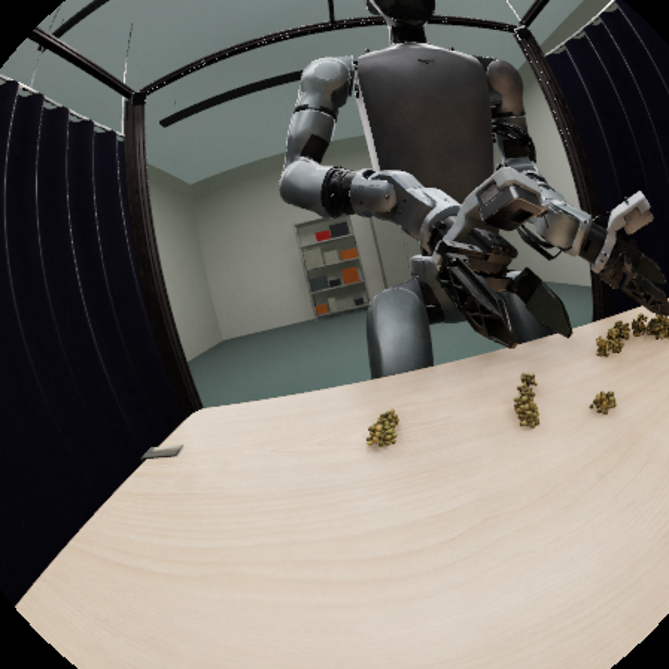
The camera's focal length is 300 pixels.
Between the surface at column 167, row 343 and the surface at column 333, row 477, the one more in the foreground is the surface at column 333, row 477.
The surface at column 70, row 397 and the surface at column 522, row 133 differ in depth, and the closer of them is the surface at column 522, row 133.
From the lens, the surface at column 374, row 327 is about 42.1 centimeters away.
